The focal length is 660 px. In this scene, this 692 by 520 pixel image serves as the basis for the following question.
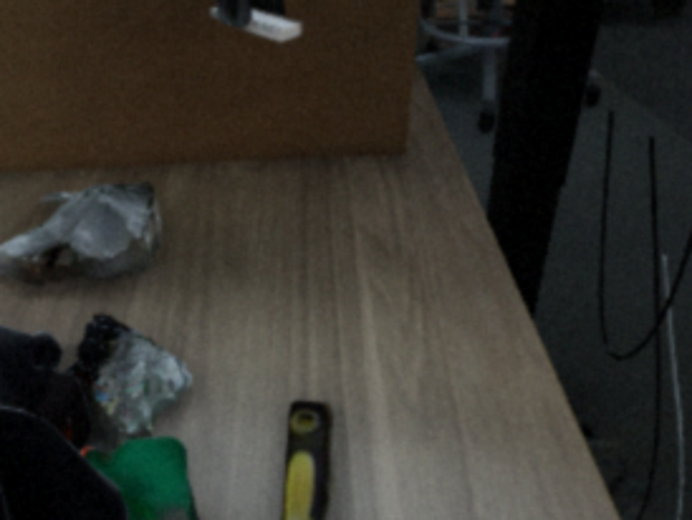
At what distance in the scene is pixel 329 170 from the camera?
0.66m

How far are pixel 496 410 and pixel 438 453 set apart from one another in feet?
0.16

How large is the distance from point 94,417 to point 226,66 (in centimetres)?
34.1

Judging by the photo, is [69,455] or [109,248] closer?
[69,455]

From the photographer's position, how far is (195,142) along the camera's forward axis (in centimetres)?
64.3

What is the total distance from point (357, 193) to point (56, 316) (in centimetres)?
28.8

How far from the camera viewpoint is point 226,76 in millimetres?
602

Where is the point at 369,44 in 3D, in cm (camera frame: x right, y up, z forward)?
(2.1, 20.0, 60.3)

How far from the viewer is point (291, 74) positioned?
0.61m

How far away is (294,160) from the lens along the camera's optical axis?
66.8 cm

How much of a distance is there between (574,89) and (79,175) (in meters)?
0.58

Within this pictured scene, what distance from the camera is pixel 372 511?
1.256 ft

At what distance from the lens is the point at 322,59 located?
0.60 meters

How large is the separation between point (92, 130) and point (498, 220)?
22.96 inches

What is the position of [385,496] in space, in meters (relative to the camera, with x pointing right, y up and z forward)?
(0.016, -0.123, 0.390)

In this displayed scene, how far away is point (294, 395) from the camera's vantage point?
438 millimetres

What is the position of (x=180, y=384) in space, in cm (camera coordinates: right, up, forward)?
(-10.6, -7.7, 42.2)

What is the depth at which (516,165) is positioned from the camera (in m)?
0.89

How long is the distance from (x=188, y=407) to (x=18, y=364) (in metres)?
0.11
